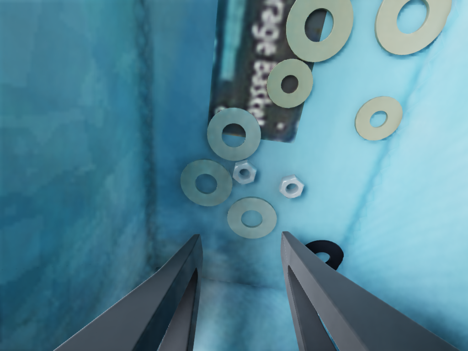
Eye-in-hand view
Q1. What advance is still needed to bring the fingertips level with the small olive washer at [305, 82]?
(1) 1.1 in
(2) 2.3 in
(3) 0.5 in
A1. (3) 0.5 in

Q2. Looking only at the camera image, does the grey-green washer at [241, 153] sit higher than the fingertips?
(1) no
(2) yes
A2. (2) yes

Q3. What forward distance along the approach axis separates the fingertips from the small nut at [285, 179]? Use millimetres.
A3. 9 mm

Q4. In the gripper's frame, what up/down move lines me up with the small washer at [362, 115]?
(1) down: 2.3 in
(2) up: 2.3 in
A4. (2) up: 2.3 in

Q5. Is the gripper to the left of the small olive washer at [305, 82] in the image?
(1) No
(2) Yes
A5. (2) Yes

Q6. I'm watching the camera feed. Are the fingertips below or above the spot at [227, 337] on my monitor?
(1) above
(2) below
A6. (1) above

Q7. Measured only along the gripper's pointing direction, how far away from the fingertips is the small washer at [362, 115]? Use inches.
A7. 0.4 in

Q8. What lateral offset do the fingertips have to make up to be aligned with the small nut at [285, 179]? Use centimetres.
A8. Right: 2.0 cm

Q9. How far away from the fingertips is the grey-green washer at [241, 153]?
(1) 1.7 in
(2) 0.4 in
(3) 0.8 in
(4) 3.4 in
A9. (1) 1.7 in

